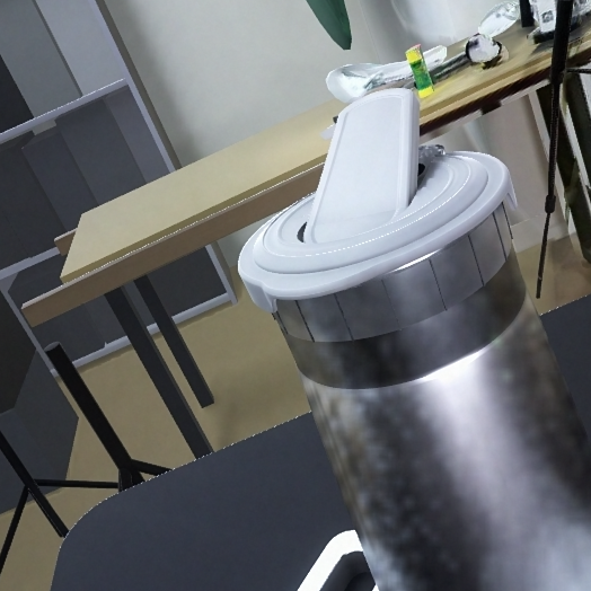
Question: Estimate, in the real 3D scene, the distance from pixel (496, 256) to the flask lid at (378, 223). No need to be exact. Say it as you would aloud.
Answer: Three centimetres

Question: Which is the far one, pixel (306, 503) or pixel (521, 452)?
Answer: Pixel (306, 503)

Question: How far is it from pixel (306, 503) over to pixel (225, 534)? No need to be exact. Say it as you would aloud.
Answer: Six centimetres

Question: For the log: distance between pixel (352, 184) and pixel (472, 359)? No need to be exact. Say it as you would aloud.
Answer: Six centimetres

